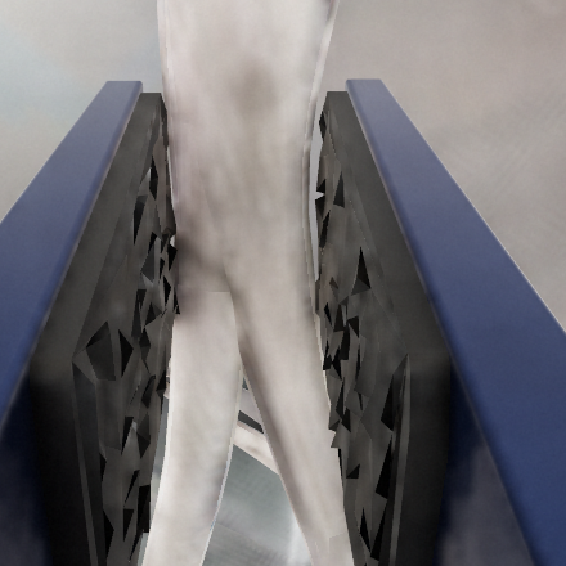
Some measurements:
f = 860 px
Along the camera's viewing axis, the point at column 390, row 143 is 6.8 centimetres out.
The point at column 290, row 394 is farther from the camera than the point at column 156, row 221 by 2.4 centimetres.
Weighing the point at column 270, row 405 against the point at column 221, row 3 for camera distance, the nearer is the point at column 221, row 3.
